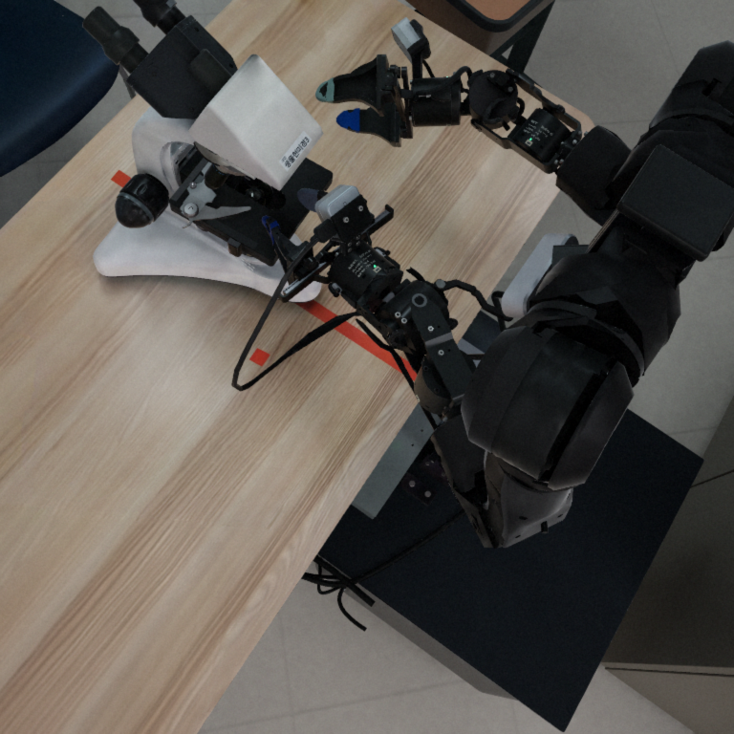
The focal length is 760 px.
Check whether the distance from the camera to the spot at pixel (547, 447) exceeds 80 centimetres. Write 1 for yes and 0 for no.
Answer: 0
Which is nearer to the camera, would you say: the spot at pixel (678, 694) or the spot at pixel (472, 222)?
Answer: the spot at pixel (472, 222)
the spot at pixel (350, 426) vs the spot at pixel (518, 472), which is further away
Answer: the spot at pixel (350, 426)
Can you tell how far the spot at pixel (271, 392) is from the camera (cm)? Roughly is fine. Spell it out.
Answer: one hundred centimetres
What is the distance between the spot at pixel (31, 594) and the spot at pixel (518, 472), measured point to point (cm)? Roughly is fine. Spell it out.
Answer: sixty-two centimetres
